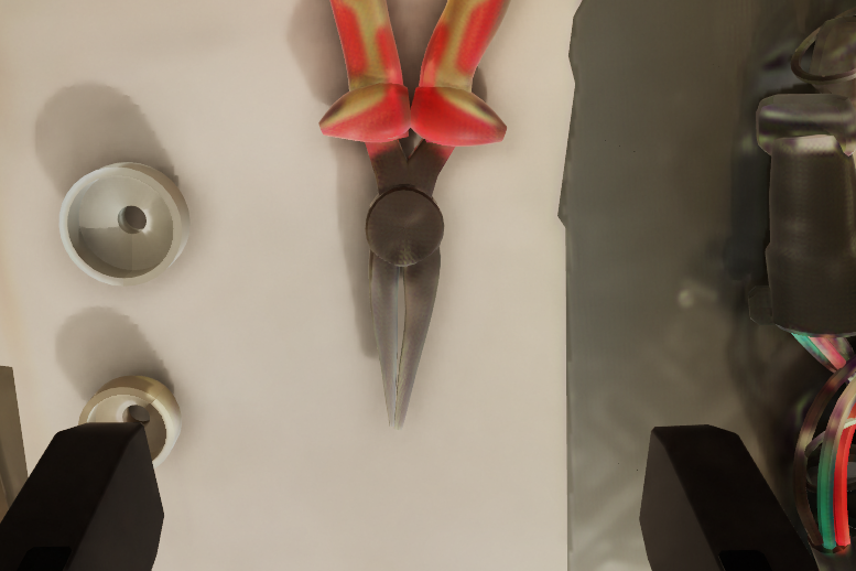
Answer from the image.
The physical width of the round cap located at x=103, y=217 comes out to 3 centimeters.
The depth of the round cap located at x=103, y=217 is 18 centimeters.
